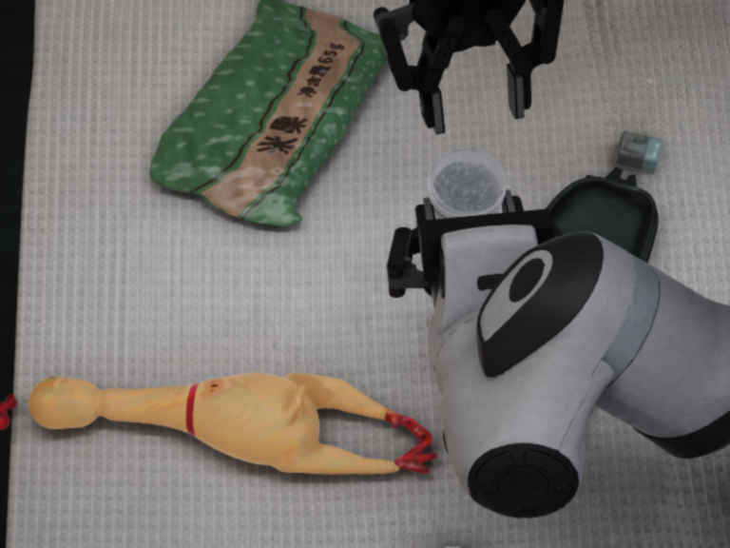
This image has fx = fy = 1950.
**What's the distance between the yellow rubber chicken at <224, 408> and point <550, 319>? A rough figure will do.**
0.4 m

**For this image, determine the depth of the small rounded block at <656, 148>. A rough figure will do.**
1.6 m

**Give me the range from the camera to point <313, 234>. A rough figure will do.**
1.6 m

